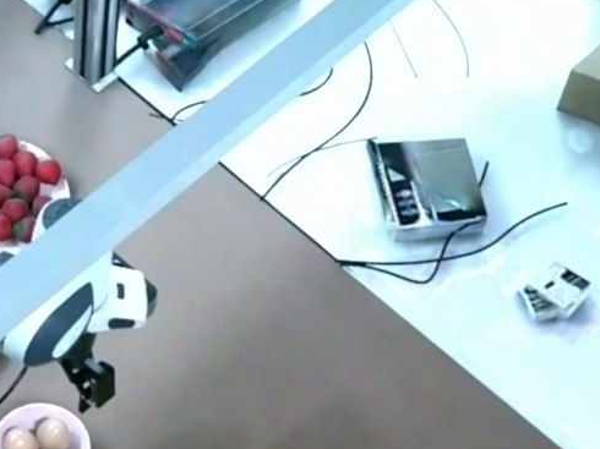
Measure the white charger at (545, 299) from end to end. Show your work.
Physical size ≈ 8.4 cm
Endpoints: (528, 316), (574, 271)
Size in pixels = sqrt((574 - 528)^2 + (316 - 271)^2) = 64 px
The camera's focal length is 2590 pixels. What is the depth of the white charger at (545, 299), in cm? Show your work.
Distance = focal length * physical size / size in pixels = 2590 * 8.4 / 64 = 339.9 cm
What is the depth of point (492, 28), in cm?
357.9
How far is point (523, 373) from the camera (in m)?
3.317
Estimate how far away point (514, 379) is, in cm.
331.2
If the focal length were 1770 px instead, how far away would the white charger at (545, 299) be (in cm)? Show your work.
Distance = focal length * physical size / size in pixels = 1770 * 8.4 / 64 = 232.3 cm
